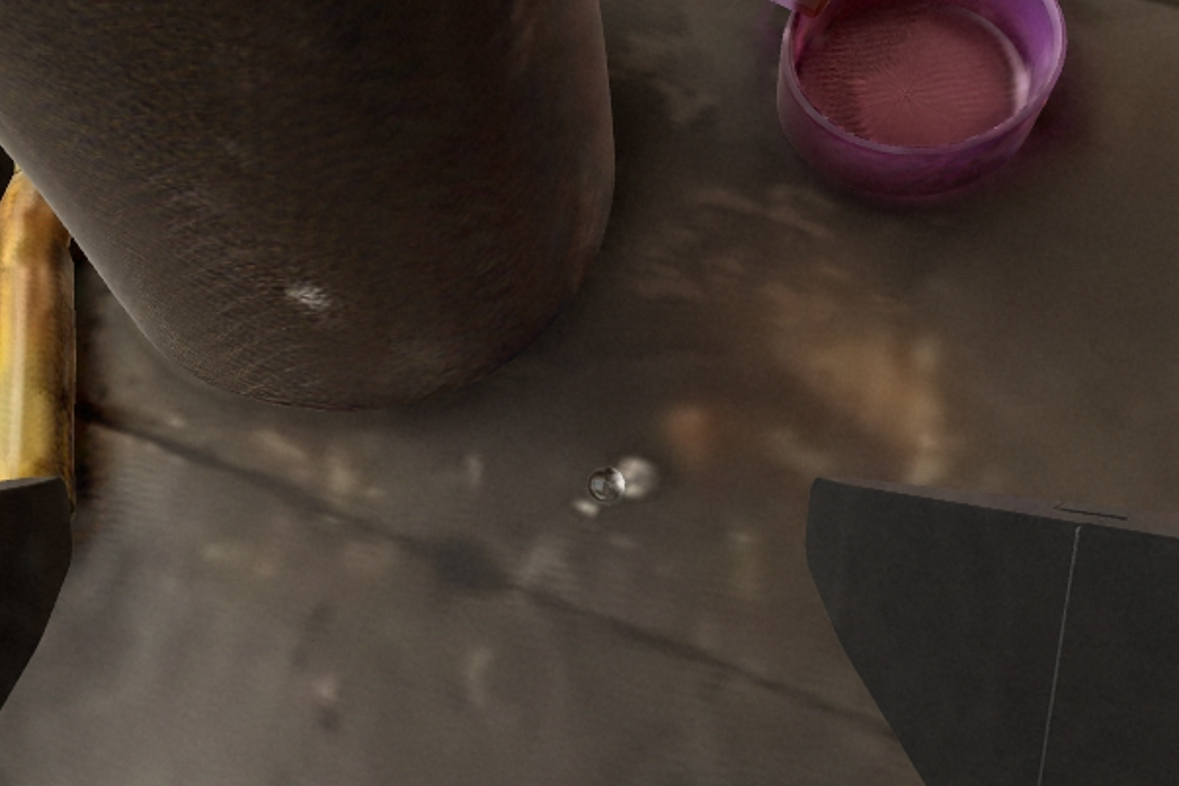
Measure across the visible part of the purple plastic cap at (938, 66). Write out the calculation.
Physical size ≈ 5.1 cm
Edges: (780, 60), (1061, 71)
Size in pixels = √((1061 − 780)² + (71 − 60)²) = 281 px
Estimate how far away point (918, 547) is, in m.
0.124
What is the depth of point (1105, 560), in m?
0.096
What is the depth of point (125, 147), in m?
0.178
